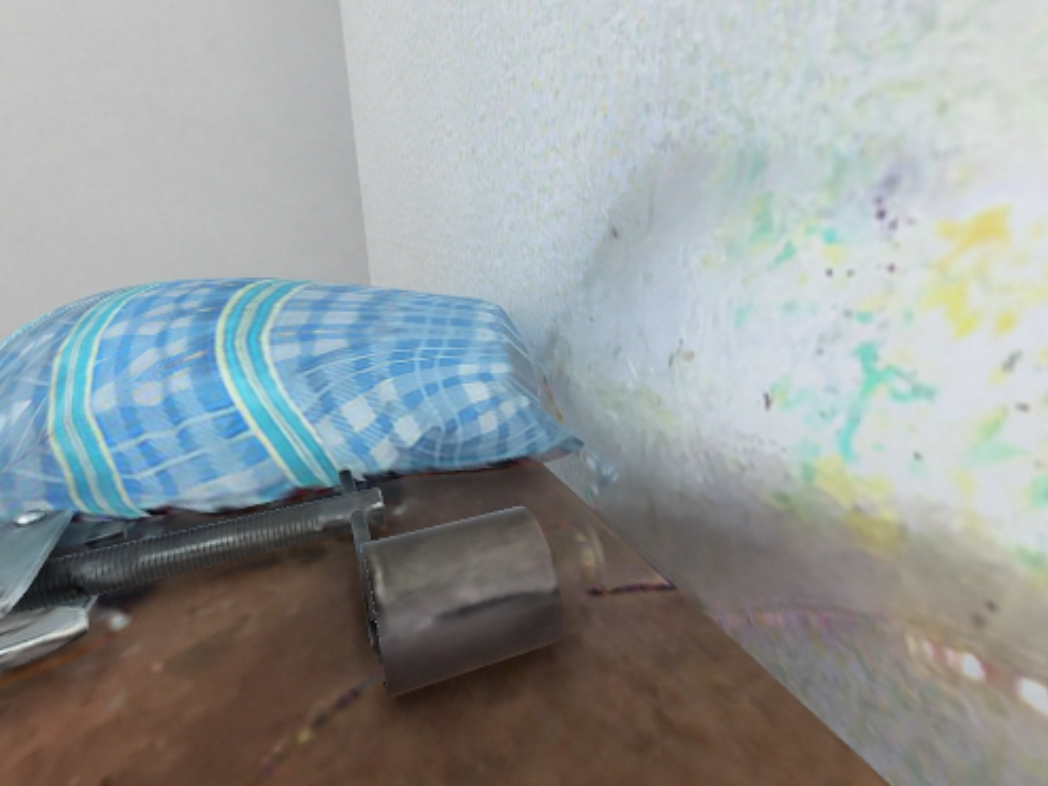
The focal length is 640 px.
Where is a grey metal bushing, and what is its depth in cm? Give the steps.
Position in the image: (492, 592)
Edges: (377, 620), (556, 577)
Size in the image = sqrt((556 - 377)**2 + (620 - 577)**2) = 184 px
Real size ~ 5.1 cm
Distance from the camera = focal length * real size / size in the image = 640 * 5.1 / 184 = 17.7 cm
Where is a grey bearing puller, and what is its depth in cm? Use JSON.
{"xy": [28, 558], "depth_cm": 21.8}
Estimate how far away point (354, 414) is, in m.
0.285
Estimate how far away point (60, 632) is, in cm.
19.7
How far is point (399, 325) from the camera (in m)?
0.346
